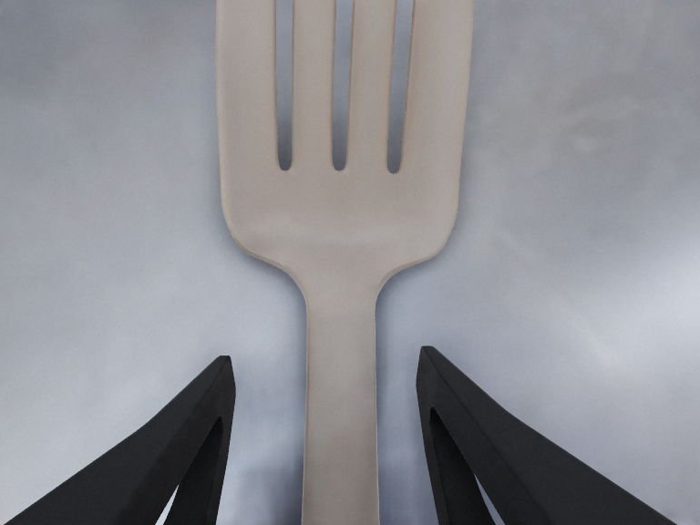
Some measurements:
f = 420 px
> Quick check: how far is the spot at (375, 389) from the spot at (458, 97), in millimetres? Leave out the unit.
89
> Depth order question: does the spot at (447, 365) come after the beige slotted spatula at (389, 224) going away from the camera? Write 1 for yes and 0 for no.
0
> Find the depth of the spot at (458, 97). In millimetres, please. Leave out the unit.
128
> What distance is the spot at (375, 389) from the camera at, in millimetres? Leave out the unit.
115
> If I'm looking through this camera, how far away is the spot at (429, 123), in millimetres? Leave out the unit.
130
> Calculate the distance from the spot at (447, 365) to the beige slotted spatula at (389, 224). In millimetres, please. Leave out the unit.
55
